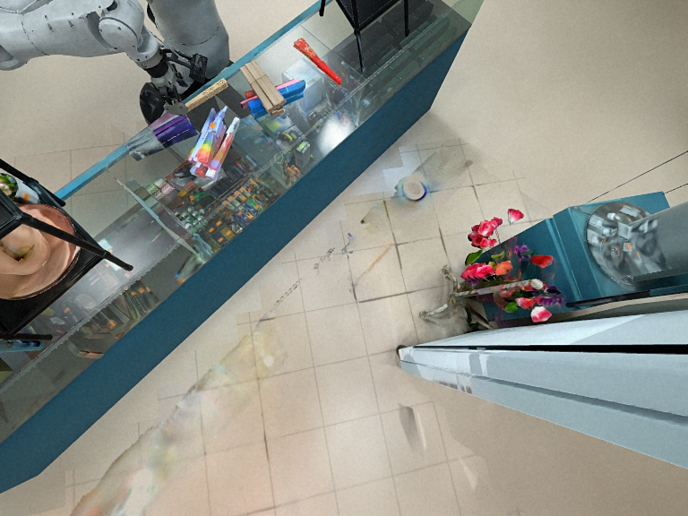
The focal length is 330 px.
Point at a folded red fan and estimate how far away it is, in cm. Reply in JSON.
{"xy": [299, 46], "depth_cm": 121.0}
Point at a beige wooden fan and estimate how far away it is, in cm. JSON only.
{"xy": [191, 104], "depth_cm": 111.6}
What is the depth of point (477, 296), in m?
1.73
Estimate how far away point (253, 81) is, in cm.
108.2
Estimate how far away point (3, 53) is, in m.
0.77
